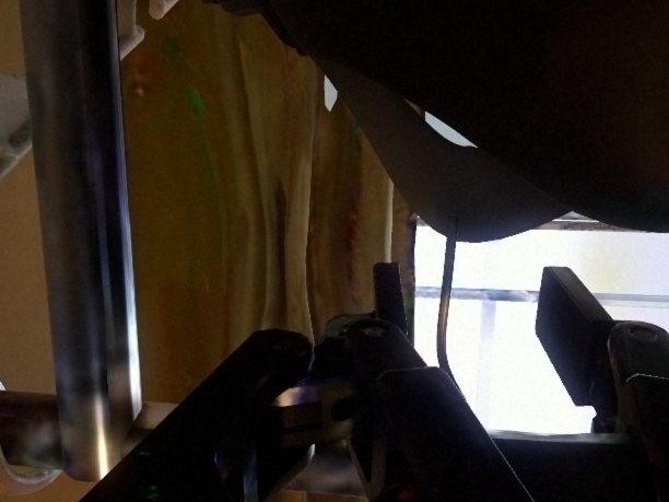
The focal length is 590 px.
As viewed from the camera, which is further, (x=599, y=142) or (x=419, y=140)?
(x=419, y=140)

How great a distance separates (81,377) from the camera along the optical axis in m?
0.17

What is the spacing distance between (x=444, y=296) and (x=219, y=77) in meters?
0.74

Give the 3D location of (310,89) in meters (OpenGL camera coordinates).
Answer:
(-0.033, 0.229, -0.835)

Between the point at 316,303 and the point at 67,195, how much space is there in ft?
2.88

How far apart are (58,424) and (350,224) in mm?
732

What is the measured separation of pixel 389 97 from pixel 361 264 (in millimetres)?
717

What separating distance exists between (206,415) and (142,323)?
990 millimetres

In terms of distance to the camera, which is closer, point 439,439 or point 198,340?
point 439,439

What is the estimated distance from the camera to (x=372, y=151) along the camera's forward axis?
33.09 inches

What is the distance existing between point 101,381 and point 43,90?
79 mm

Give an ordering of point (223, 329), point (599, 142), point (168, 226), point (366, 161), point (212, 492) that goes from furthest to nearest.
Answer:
point (168, 226)
point (223, 329)
point (366, 161)
point (599, 142)
point (212, 492)

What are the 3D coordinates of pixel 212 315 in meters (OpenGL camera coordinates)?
(-0.200, -0.106, -0.971)

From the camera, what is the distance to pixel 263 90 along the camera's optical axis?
3.131 feet

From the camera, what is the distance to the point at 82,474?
17.1cm

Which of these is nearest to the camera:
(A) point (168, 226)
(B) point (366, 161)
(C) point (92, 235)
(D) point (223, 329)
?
(C) point (92, 235)

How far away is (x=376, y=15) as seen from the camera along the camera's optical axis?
11.1 cm

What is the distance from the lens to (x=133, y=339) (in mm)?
174

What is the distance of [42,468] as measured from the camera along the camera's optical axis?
18.6cm

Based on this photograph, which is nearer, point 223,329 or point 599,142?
point 599,142

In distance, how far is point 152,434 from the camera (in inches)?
3.58

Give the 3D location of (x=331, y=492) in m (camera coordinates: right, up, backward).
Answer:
(-0.001, -0.070, -0.170)

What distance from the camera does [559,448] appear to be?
9.2 centimetres
